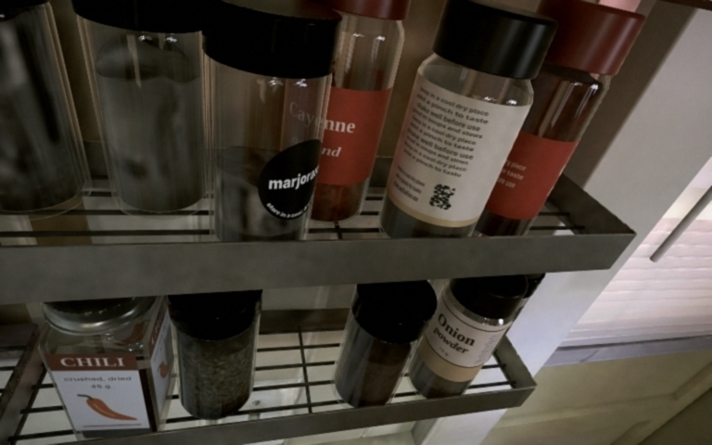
1. From this vantage point, how far off is pixel 12,441? [inches] Tell me briefly.
The image puts pixel 12,441 at a depth of 7.8 inches.
2. From this vantage point, how far off is pixel 160,405? [inches] Tell me briefly.
The image puts pixel 160,405 at a depth of 7.9 inches.
3. From this vantage point, how far off is the spice jar located at 460,158? [inches] Answer in a sentence.
The image puts the spice jar located at 460,158 at a depth of 5.8 inches.
4. From this vantage point, how far off is the marjoram jar located at 256,144? [inches] Answer in a sentence.
The image puts the marjoram jar located at 256,144 at a depth of 4.8 inches.
5. From this vantage point, how far off is pixel 551,181? [inches] Tell me briefly.
The image puts pixel 551,181 at a depth of 7.2 inches.
6. From this vantage point, how far off is pixel 547,356? [inches] Tell me briefly.
The image puts pixel 547,356 at a depth of 14.7 inches.
